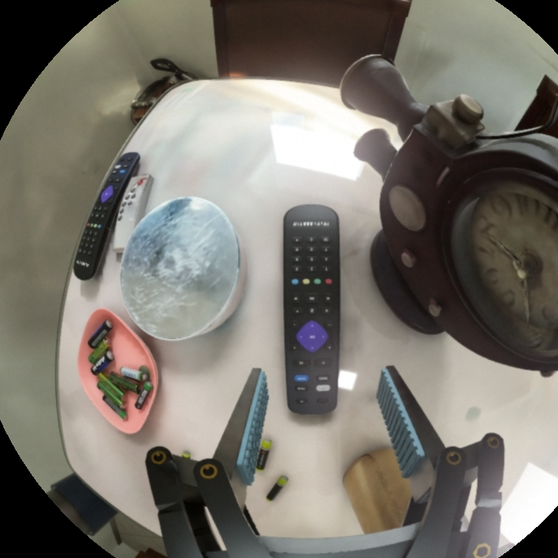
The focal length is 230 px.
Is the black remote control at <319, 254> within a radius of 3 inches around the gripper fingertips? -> No.
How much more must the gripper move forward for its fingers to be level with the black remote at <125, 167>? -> Moving straight along its axis, the tool tip reaches the level of the black remote at <125, 167> after 165 millimeters.
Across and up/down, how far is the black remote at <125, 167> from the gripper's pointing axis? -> The alignment correction needed for the black remote at <125, 167> in the gripper's own frame is 272 millimeters to the left and 182 millimeters up.
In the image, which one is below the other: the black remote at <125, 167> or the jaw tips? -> In the image, the jaw tips are below the black remote at <125, 167>.
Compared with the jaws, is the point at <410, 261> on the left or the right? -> To center on the point at <410, 261>, the arm must translate right.
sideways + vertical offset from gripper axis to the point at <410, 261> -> The sideways and vertical offset from the gripper's axis to the point at <410, 261> is 65 millimeters to the right and 62 millimeters up.
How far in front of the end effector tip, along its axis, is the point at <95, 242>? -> To be level with the point at <95, 242>, the gripper must still advance 113 millimeters.
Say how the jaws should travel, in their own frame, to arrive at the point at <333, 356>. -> The fingertips will meet the point at <333, 356> after a gripper-frame move of 14 millimeters to the right, 28 millimeters down and 65 millimeters forward.
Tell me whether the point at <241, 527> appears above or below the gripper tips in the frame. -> In the frame, the point at <241, 527> is below the gripper tips.
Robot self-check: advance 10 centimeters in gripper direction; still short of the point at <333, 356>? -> No.
